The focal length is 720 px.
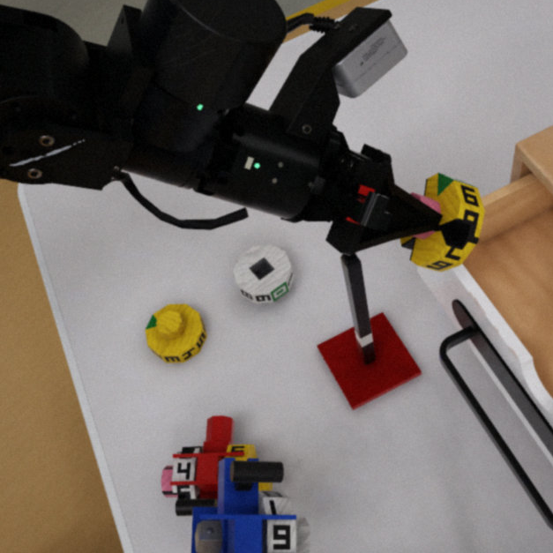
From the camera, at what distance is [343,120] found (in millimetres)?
893

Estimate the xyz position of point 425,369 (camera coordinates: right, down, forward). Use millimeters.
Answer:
(146, 91, 706)

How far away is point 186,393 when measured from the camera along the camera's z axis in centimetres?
73.9

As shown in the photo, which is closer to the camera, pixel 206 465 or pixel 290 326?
pixel 206 465

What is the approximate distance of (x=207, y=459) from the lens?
2.044 feet

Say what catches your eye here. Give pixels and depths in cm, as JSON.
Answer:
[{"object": "yellow wheel", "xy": [428, 245], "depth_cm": 46.9}, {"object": "white wheel", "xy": [265, 268], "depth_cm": 77.7}, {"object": "red stand", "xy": [378, 369], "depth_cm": 70.5}]

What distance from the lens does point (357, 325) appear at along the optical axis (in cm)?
63.8

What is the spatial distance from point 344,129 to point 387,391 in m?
0.348

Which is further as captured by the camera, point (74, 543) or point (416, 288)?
point (74, 543)

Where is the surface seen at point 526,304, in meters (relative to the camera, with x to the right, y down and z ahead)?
(0.204, 0.023, 0.587)

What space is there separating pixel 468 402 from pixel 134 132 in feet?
1.034

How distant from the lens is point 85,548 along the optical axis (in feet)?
4.706

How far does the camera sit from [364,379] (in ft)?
2.305

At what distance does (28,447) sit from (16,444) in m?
0.032

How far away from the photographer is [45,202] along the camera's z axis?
0.913 m

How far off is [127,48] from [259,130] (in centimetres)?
8.4

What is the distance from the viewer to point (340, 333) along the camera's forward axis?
73.3cm

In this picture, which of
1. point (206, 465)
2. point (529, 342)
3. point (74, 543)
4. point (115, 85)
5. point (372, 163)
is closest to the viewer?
point (115, 85)
